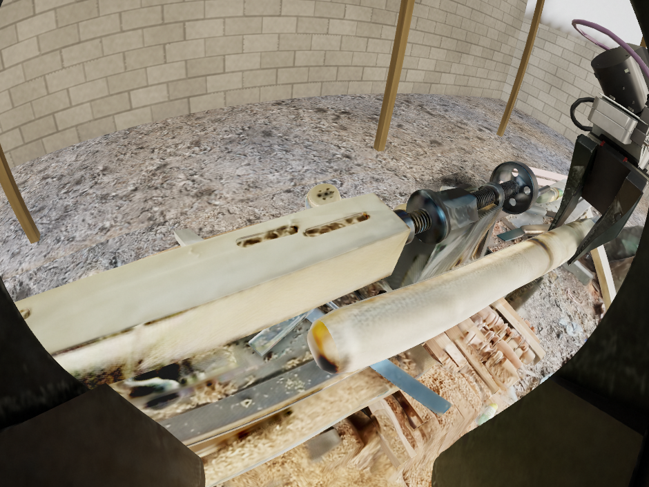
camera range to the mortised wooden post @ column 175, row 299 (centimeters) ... 22.5
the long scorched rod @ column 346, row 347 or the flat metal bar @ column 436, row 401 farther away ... flat metal bar
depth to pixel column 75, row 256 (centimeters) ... 144.3
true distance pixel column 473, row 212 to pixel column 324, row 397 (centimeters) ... 32.9
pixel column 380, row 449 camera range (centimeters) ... 78.4
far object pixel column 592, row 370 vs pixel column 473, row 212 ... pixel column 473, row 212
